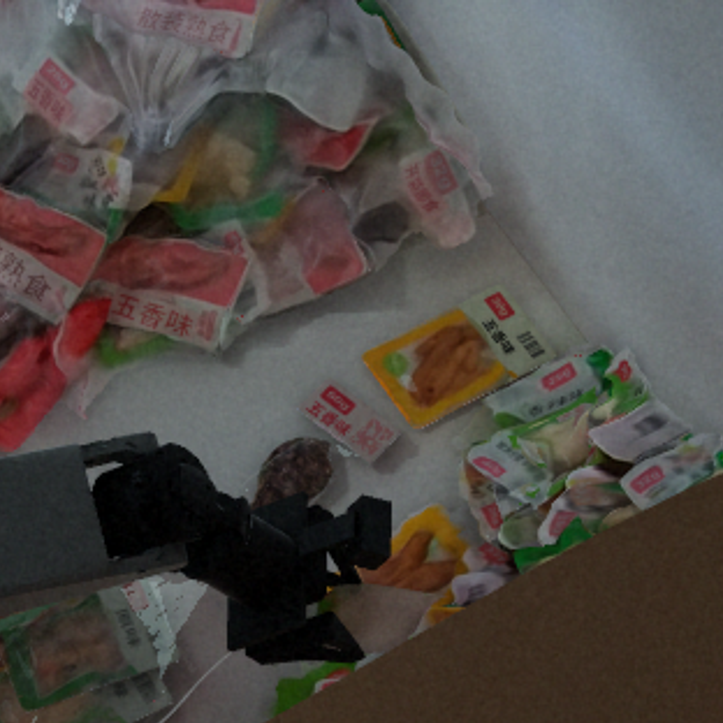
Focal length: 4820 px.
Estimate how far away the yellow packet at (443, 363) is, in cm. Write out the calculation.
Physical span ≈ 12.8 cm
Opposite edges: (387, 393), (530, 318)
Span in pixels = √((530 − 387)² + (393 − 318)²) = 161 px
Depth = focal length × physical span / span in pixels = 4820 × 12.8 / 161 = 383.2 cm
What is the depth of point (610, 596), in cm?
271.7
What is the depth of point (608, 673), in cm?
269.2
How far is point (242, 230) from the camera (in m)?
3.68
